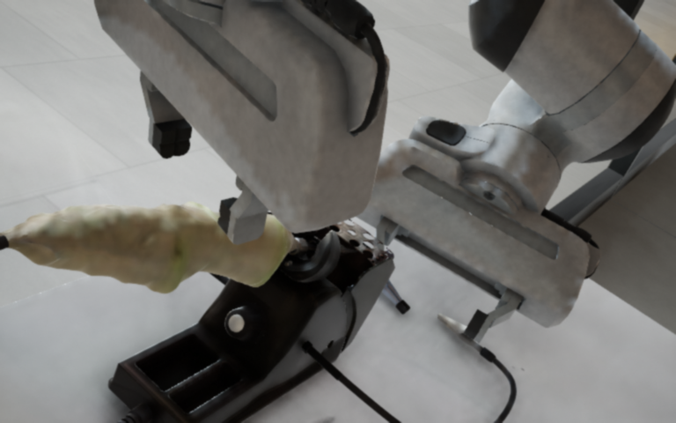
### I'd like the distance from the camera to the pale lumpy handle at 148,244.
The camera is 0.36 metres from the pale lumpy handle at 148,244.

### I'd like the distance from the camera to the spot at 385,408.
The camera is 0.51 metres from the spot at 385,408.

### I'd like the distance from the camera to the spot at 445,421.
The camera is 0.52 metres from the spot at 445,421.

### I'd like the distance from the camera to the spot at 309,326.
The camera is 0.46 metres from the spot at 309,326.

